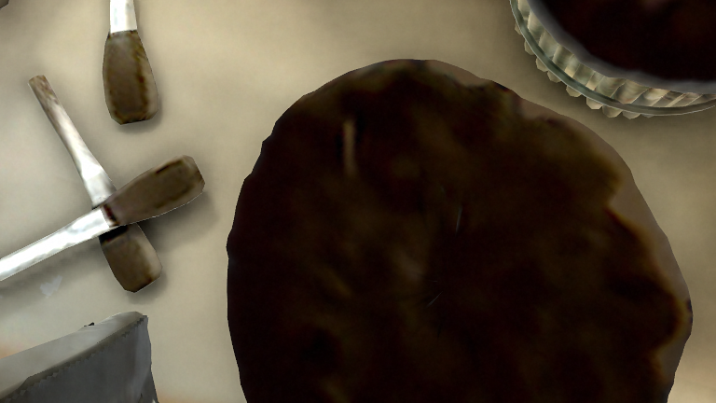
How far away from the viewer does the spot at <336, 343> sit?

0.115m

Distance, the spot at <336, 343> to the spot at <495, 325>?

0.023m

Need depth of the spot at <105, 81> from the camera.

0.167m

